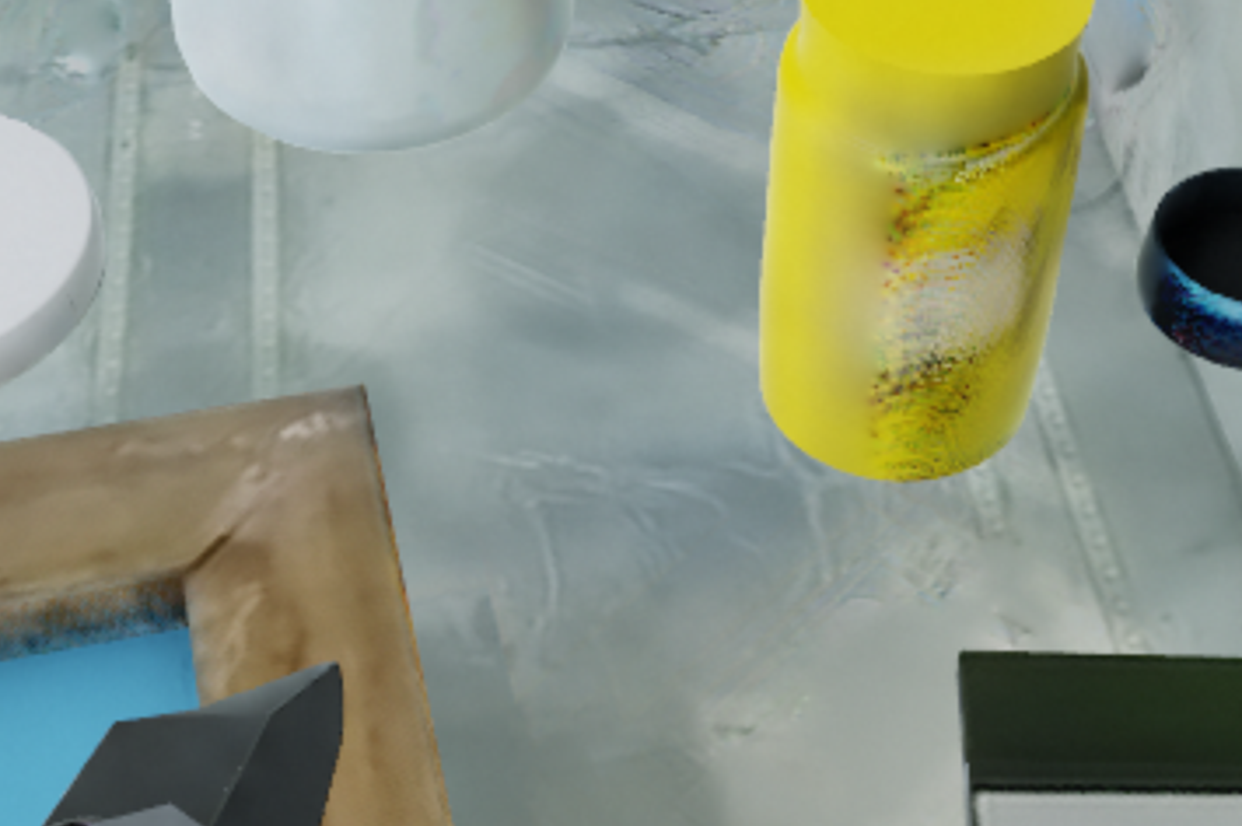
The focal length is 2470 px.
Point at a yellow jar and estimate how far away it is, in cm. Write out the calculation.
Position in the image: (883, 134)
Opposite edges: (770, 174), (1070, 202)
Size in pixels = √((1070 − 770)² + (202 − 174)²) = 301 px
True size ≈ 5.7 cm
Depth = focal length × true size / size in pixels = 2470 × 5.7 / 301 = 46.8 cm
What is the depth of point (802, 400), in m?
0.492
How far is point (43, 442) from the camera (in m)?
0.474
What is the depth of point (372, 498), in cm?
46.7
